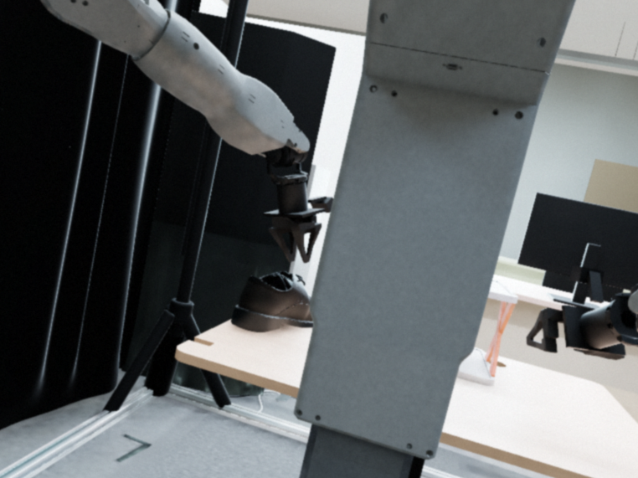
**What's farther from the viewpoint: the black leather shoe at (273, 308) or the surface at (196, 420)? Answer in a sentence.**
For the black leather shoe at (273, 308) versus the surface at (196, 420), the deeper object is the surface at (196, 420).

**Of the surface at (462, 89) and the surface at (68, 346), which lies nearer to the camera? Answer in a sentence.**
Out of the surface at (462, 89) and the surface at (68, 346), closest to the camera is the surface at (462, 89).

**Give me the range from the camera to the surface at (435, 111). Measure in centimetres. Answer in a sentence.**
The estimated depth of the surface at (435, 111) from the camera is 59 cm.

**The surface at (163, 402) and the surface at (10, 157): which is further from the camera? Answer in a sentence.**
Comparing how far the surface at (163, 402) and the surface at (10, 157) are from the camera, the farther is the surface at (163, 402).

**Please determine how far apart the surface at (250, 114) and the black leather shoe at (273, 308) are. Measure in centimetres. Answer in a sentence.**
In the real scene, the surface at (250, 114) and the black leather shoe at (273, 308) are separated by 38 cm, point to point.

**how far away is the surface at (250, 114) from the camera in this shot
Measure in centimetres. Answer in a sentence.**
The picture puts the surface at (250, 114) at a depth of 95 cm.

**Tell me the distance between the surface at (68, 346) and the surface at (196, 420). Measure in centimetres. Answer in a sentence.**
The actual distance between the surface at (68, 346) and the surface at (196, 420) is close to 59 cm.

